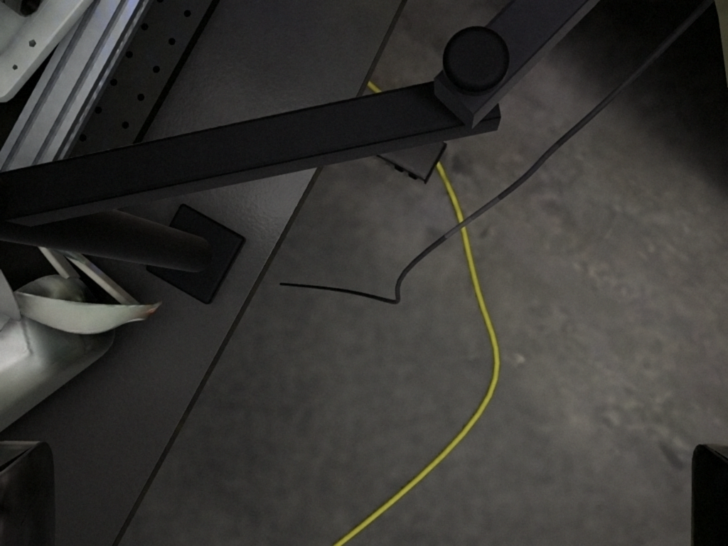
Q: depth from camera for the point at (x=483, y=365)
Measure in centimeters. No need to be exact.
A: Looks like 142 cm.
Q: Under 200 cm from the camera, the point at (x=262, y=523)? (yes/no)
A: yes
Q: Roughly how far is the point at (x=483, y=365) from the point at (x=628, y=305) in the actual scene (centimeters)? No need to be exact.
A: Roughly 26 cm in a straight line.
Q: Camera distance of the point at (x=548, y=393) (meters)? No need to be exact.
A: Looks like 1.41 m.
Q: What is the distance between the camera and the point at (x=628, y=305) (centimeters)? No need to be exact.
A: It's about 141 cm away.
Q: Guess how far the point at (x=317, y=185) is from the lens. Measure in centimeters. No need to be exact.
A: Depth: 146 cm.
